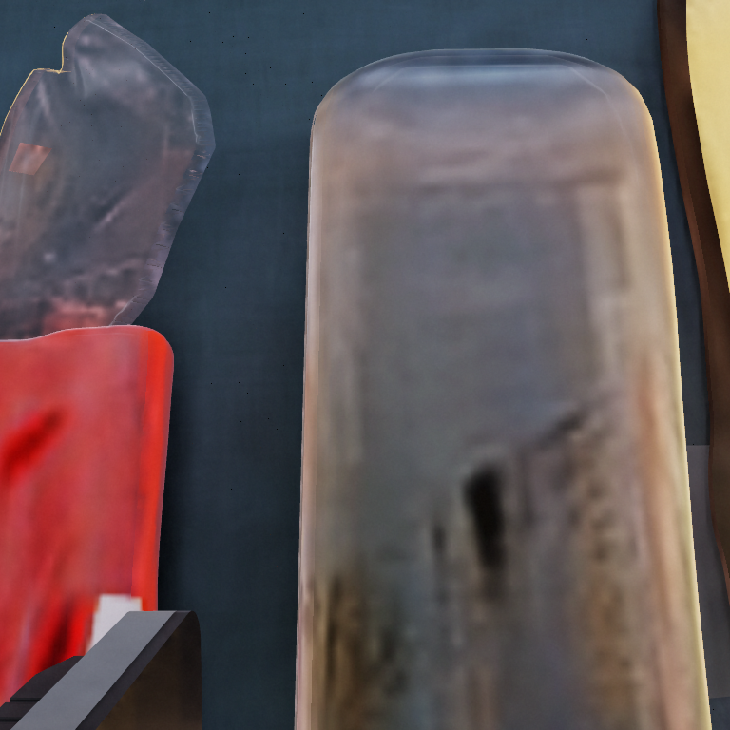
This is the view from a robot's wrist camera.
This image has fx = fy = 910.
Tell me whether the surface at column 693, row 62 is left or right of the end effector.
right
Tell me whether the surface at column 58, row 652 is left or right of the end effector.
left
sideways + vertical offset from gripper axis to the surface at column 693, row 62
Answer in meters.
right by 0.048, up by 0.099
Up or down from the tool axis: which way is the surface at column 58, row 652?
down
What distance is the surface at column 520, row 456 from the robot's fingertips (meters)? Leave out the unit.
0.033
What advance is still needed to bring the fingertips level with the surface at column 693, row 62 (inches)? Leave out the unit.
4.4
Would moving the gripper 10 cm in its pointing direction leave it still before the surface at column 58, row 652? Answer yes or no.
no
